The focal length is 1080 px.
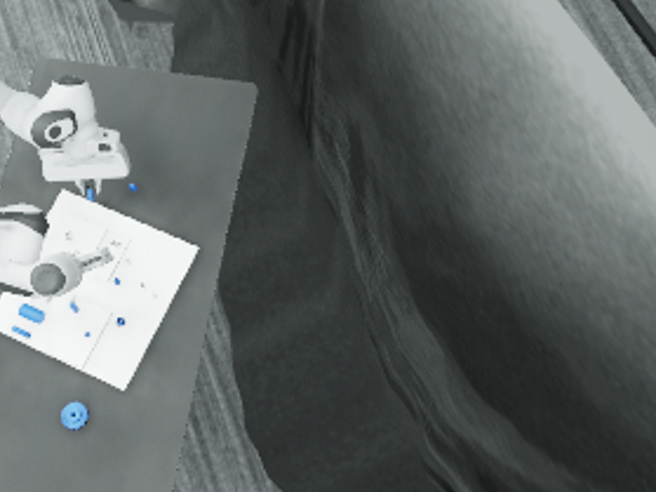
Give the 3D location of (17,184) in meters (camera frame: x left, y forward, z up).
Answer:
(0.782, 2.673, 0.154)

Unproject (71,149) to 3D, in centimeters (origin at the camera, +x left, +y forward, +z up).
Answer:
(58.3, 242.2, 21.9)

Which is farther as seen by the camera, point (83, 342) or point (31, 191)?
point (31, 191)

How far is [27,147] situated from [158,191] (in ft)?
1.22

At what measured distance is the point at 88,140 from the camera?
241.6cm

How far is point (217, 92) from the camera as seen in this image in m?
2.75

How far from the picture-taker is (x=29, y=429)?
2.45 meters

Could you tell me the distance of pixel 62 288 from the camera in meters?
2.17

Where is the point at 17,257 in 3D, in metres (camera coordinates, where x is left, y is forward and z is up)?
(0.638, 2.179, -0.024)

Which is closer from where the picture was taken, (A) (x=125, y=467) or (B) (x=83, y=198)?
(A) (x=125, y=467)

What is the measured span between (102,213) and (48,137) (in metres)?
0.34

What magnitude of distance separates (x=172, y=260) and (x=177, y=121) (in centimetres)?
37.8

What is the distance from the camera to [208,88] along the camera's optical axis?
9.031 ft

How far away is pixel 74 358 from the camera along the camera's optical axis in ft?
8.16

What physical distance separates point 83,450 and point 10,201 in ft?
2.18

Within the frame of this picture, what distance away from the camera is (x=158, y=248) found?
259.3 cm

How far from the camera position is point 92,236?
2.60 meters

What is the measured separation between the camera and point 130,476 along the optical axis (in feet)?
7.90

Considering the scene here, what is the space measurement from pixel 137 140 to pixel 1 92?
444mm

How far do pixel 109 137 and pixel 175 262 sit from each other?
343mm
